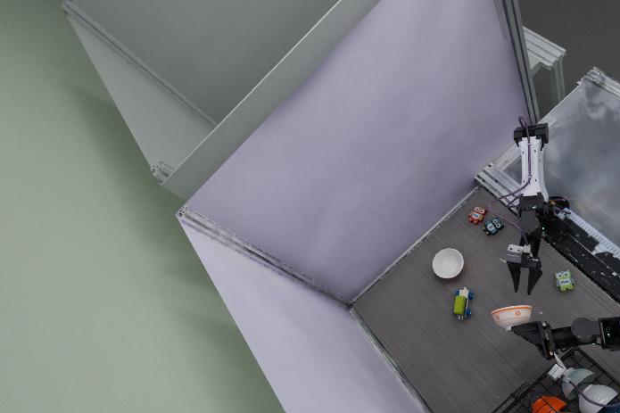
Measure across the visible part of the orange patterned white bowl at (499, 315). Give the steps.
Real span: about 9.7 cm
Edges: (496, 321), (530, 315)
Span in the image = sqrt((530 - 496)^2 + (321 - 315)^2) = 35 px
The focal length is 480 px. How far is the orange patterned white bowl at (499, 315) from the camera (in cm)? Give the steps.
Depth = focal length * real span / span in the image = 480 * 9.7 / 35 = 133.0 cm
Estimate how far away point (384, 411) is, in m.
1.40
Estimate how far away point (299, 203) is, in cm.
147.4
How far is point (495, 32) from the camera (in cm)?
144.6
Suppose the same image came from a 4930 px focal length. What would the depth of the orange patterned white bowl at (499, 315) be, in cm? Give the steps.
Depth = focal length * real span / span in the image = 4930 * 9.7 / 35 = 1366.3 cm
